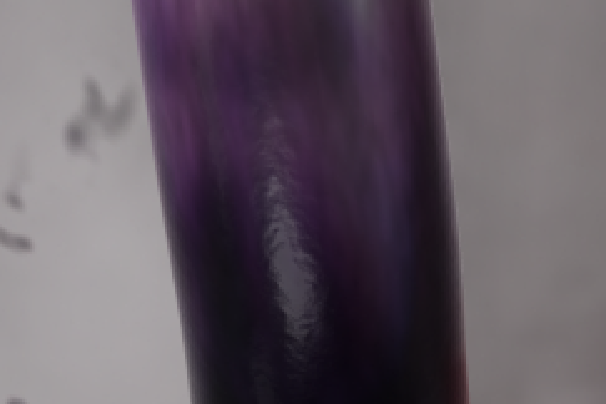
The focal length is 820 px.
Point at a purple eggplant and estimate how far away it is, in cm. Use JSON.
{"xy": [300, 26], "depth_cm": 6.6}
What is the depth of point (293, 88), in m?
0.068
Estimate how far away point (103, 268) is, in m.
0.166
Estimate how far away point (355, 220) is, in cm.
7.2
